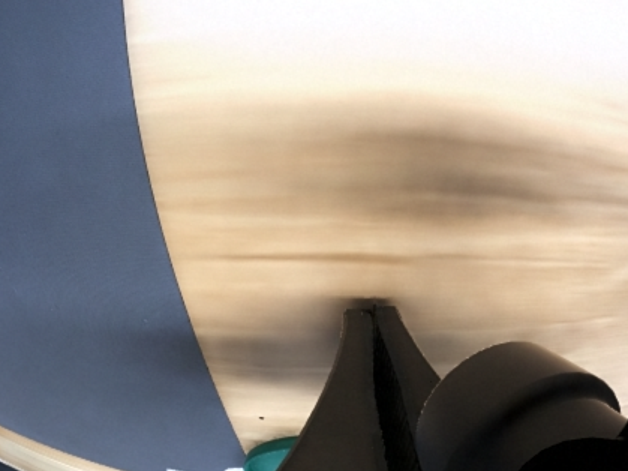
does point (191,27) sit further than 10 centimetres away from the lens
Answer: no
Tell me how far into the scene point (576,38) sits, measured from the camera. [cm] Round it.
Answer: approximately 6 centimetres
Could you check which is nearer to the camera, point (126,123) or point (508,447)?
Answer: point (508,447)
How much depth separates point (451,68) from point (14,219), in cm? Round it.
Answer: approximately 3 centimetres
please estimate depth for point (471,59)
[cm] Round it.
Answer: approximately 7 centimetres
